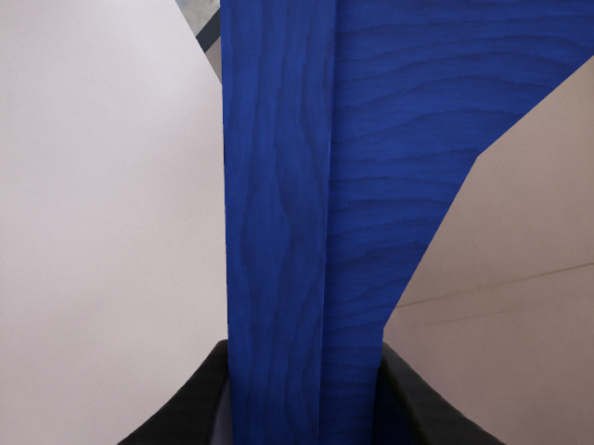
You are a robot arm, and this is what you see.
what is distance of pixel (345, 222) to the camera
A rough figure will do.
~9 centimeters
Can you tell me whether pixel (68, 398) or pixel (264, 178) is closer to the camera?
Pixel (264, 178)
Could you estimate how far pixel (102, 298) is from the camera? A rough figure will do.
~39 centimeters
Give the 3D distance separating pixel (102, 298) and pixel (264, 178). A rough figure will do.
~36 centimeters
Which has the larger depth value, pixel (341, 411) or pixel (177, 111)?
Pixel (177, 111)
